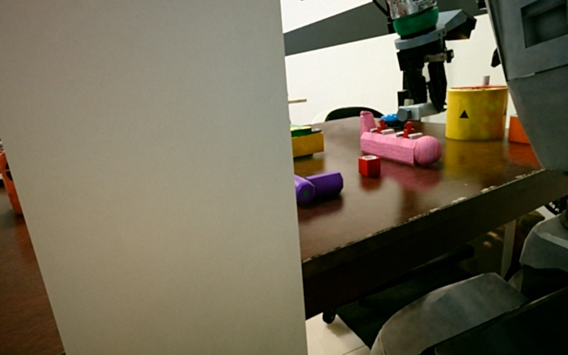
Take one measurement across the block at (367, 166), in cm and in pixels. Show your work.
Physical span ~ 3.3 cm
Edges: (358, 166), (380, 166)
Apparent span = 380 - 358 = 22 px
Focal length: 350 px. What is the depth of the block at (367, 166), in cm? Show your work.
Distance = focal length * physical span / apparent span = 350 * 3.3 / 22 = 52.5 cm
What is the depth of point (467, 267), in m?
1.532
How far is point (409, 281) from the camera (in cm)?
150.5
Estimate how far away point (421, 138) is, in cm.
54.8
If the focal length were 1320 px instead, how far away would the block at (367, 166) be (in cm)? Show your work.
Distance = focal length * physical span / apparent span = 1320 * 3.3 / 22 = 198.0 cm
